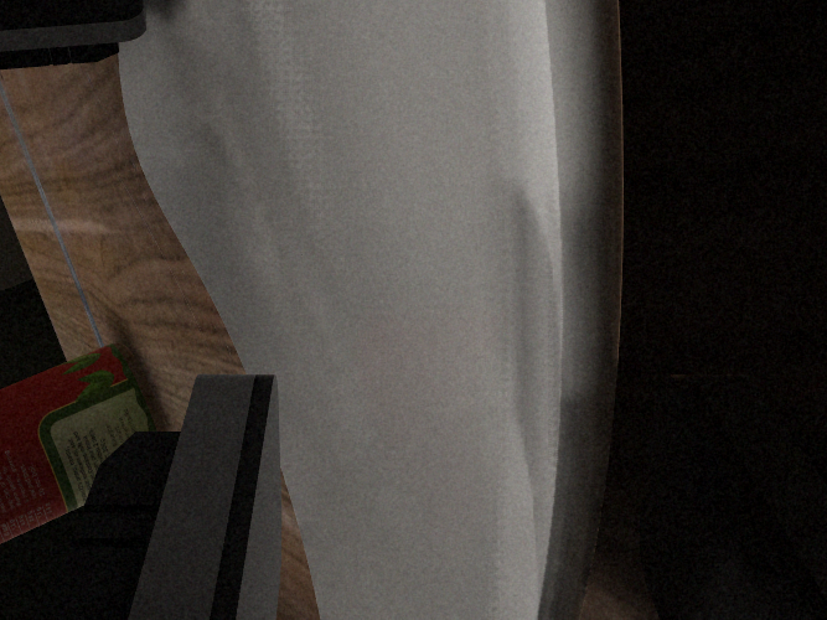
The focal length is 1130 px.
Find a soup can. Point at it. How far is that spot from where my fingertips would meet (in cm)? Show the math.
Where the fingertips would meet: pixel (470, 500), depth ≈ 9.8 cm
Soup can: pixel (39, 473), depth ≈ 50.5 cm
Ahead = object depth - fingertip depth = 50.5 - 9.8 = 40.7 cm
Right of the fingertips ≈ -14.9 cm
Down from the fingertips ≈ 7.3 cm
Straight-line distance = √(ahead² + right² + down²) = √(40.7² + (-14.9)² + 7.3²) = 44.0 cm
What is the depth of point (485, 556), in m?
0.124
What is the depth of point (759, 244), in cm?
12.2
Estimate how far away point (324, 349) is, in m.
0.207
